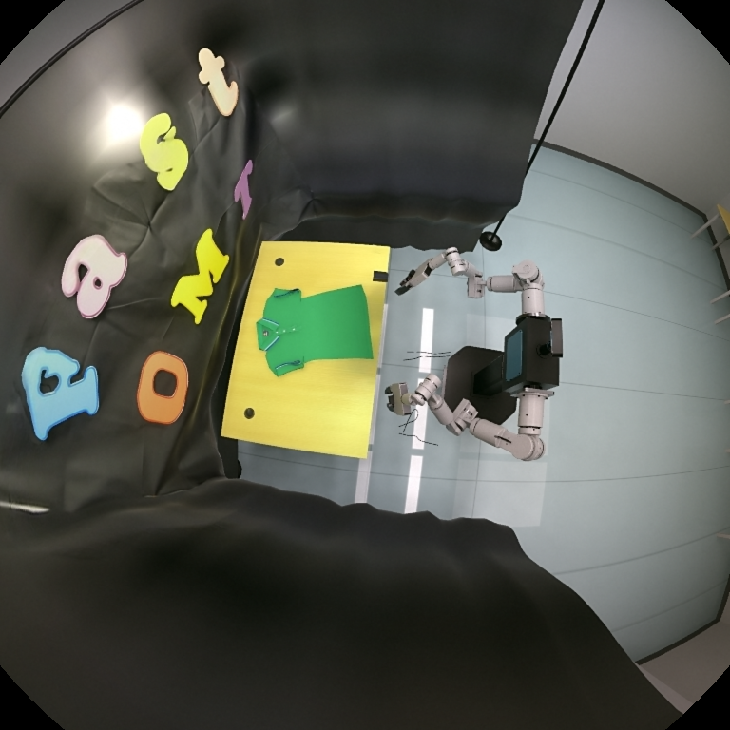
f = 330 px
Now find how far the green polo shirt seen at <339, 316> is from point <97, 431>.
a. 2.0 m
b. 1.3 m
b. 1.3 m
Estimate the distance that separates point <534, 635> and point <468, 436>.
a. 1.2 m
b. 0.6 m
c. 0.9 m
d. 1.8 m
d. 1.8 m
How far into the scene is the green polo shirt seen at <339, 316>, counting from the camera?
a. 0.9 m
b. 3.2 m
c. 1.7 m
c. 1.7 m
